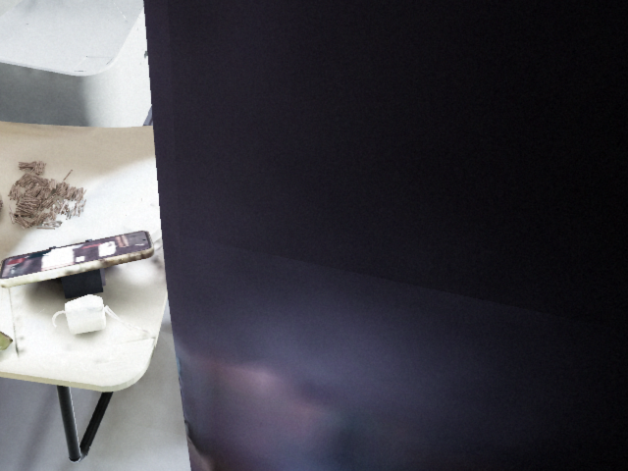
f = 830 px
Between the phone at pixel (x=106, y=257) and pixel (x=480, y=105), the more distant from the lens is the phone at pixel (x=106, y=257).
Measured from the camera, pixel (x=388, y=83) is 48.8 centimetres away.
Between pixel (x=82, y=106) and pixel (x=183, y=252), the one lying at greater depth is pixel (x=82, y=106).
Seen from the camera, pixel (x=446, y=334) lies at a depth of 65.6 centimetres.
